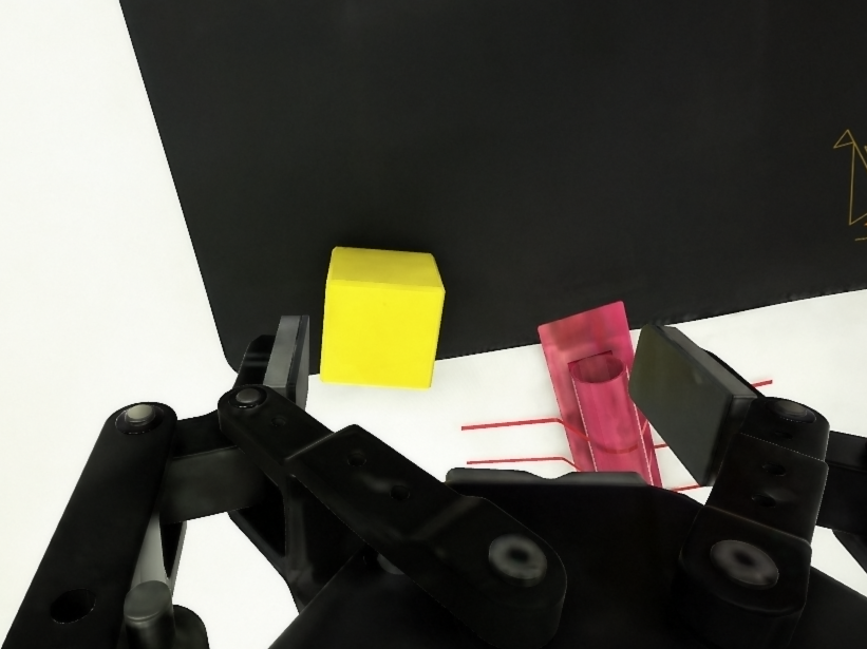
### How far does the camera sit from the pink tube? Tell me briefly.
Looks like 31.4 cm.

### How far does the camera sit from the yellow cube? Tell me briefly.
Looks like 25.7 cm.

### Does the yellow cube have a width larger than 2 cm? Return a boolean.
True

